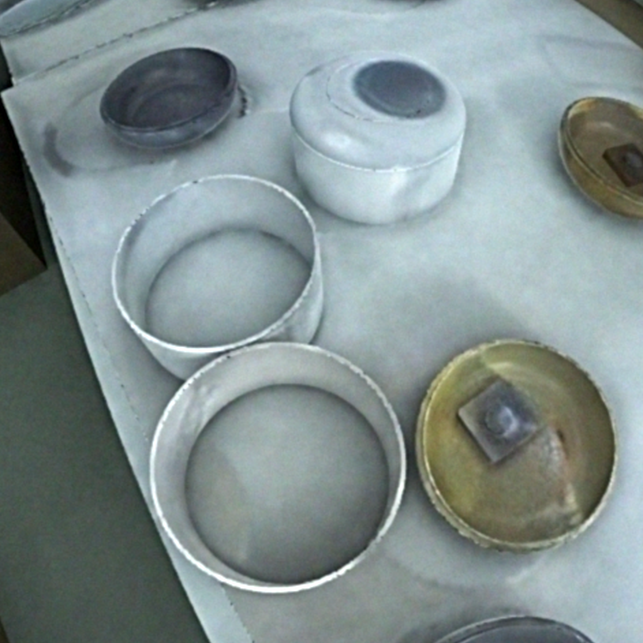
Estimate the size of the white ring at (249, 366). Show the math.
Real size ~ 14.6 cm
Opposite edges: (150, 467), (405, 467)
Size in pixels = 405 - 150 = 255 px
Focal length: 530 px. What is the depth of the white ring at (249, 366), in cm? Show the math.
Distance = focal length * real size / size in pixels = 530 * 14.6 / 255 = 30.3 cm
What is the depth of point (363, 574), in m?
0.302
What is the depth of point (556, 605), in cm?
27.2
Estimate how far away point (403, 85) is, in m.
0.367
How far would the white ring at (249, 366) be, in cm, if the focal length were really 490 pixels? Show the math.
Distance = focal length * real size / size in pixels = 490 * 14.6 / 255 = 28.1 cm
